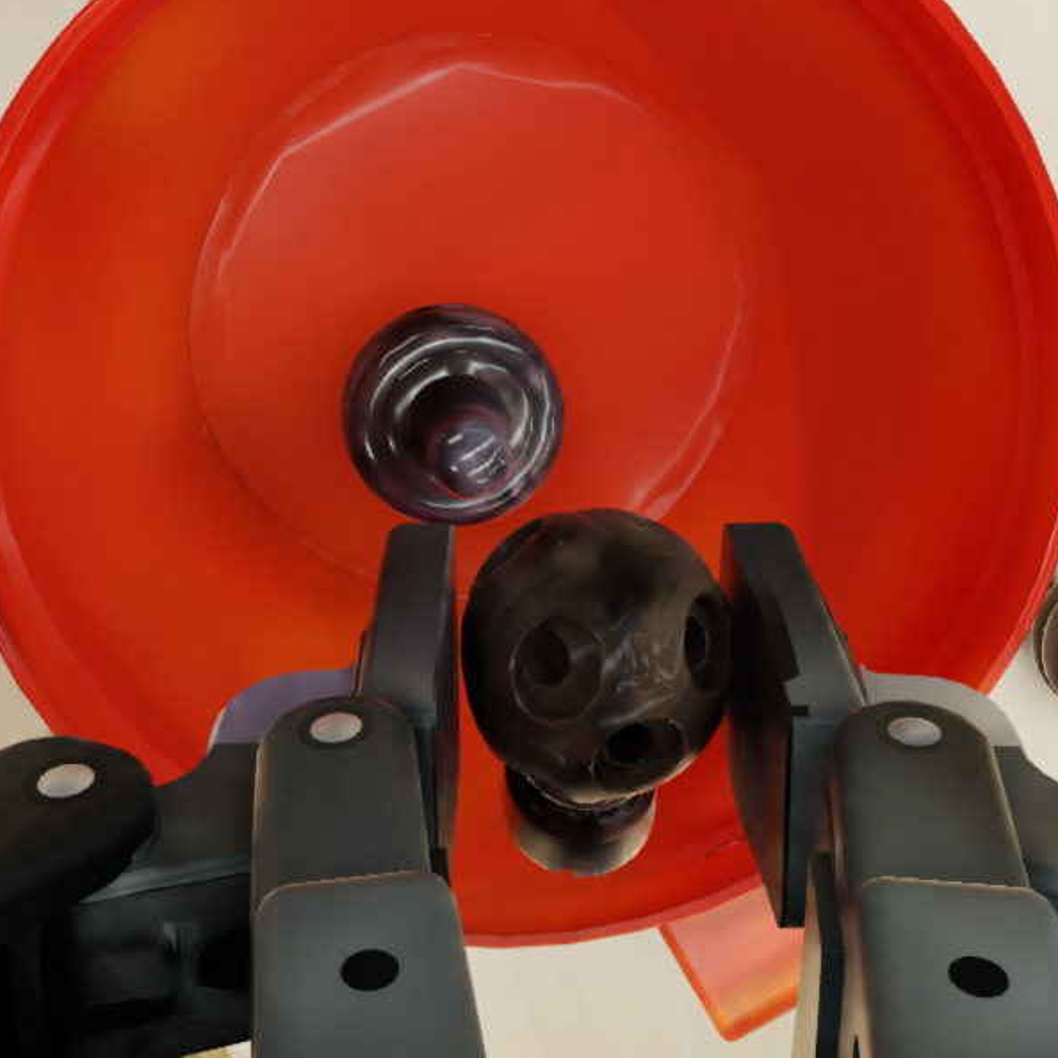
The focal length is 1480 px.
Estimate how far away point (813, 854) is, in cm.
10.2
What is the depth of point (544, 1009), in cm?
28.0
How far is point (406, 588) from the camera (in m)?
0.136
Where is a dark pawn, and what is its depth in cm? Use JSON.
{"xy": [463, 458], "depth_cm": 21.4}
